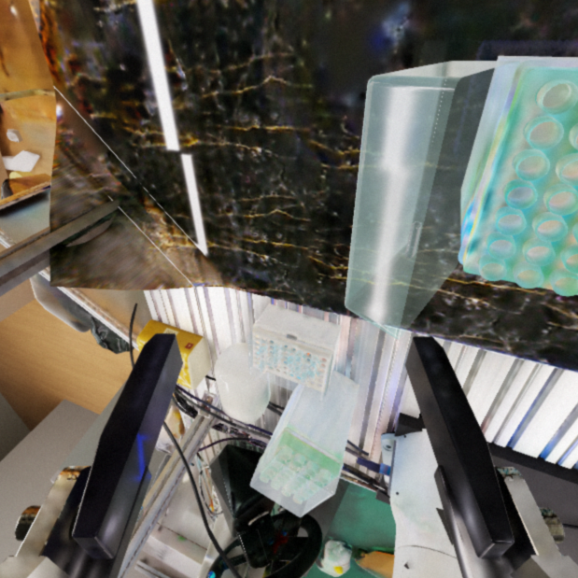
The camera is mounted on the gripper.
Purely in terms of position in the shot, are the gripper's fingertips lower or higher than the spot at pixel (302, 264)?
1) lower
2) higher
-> 1) lower
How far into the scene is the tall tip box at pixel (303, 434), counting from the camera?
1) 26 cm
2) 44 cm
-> 2) 44 cm
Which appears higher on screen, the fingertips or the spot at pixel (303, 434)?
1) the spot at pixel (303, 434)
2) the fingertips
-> 2) the fingertips
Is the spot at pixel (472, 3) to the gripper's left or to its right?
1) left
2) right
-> 2) right
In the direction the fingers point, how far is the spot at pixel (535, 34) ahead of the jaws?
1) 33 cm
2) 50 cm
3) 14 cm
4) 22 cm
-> 4) 22 cm
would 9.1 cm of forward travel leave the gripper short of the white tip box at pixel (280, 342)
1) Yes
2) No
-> 1) Yes
